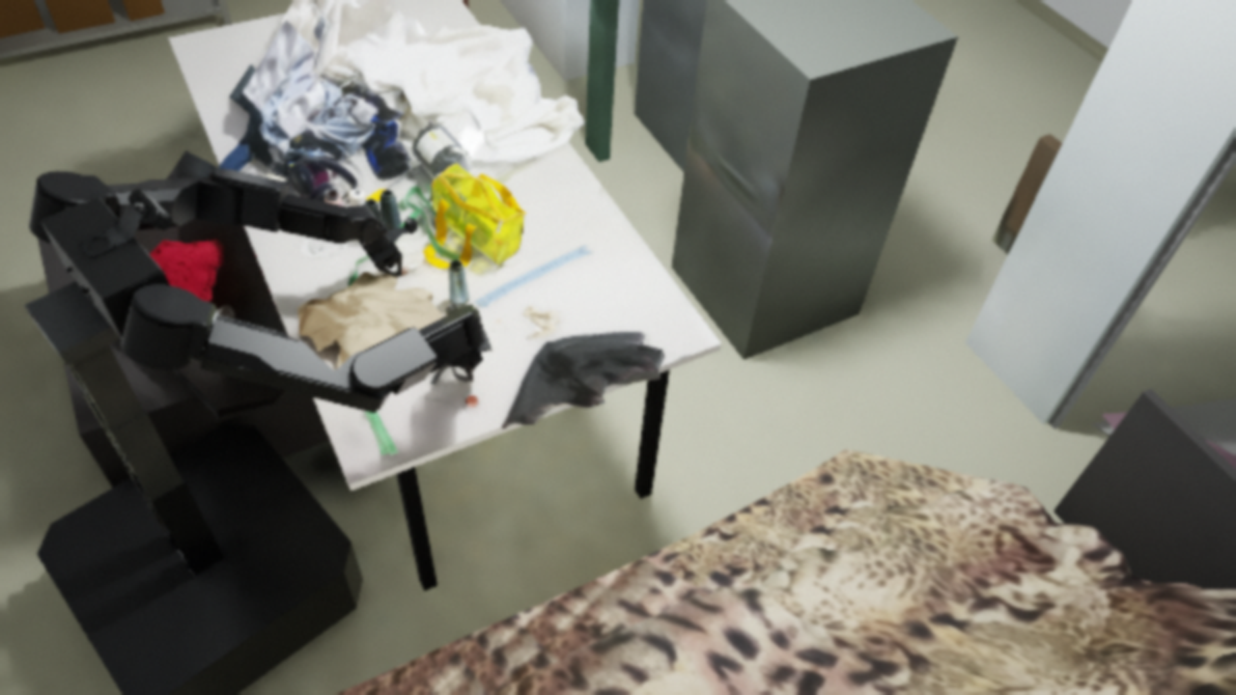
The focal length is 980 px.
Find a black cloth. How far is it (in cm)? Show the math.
Pixel: (624, 356)
Edge pixels: (519, 389), (658, 348)
Size in pixels = √((658 - 519)² + (389 - 348)²) = 145 px
Real size ≈ 33.9 cm
Distance from the camera = focal length · real size / size in pixels = 980 · 33.9 / 145 = 229.1 cm
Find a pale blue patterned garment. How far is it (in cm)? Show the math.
Pixel: (280, 95)
Edge pixels: (257, 67), (348, 158)
Size in pixels = √((348 - 257)² + (158 - 67)²) = 129 px
Real size ≈ 37.3 cm
Distance from the camera = focal length · real size / size in pixels = 980 · 37.3 / 129 = 283.4 cm
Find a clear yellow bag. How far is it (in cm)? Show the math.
Pixel: (497, 242)
Edge pixels: (436, 216), (525, 211)
Size in pixels = √((525 - 436)² + (216 - 211)²) = 89 px
Real size ≈ 22.5 cm
Distance from the camera = focal length · real size / size in pixels = 980 · 22.5 / 89 = 247.8 cm
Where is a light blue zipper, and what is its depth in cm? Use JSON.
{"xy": [537, 273], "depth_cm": 248.2}
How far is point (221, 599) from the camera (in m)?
2.413
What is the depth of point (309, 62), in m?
2.762
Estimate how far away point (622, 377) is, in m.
2.251
